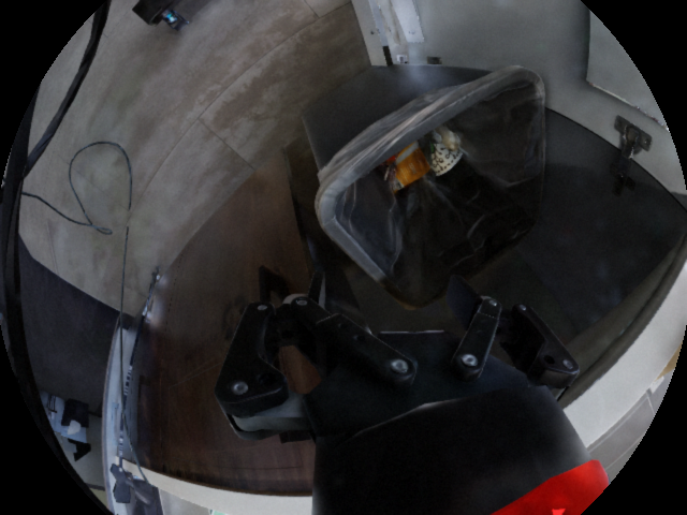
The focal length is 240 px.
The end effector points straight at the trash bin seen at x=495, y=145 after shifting 25 cm right and 14 cm up.
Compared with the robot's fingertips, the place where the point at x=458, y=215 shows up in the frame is higher.
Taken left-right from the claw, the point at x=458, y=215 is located 22 cm right.
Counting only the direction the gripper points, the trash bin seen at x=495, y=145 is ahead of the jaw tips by 25 cm.
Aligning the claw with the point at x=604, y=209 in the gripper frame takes 38 cm right and 7 cm up.
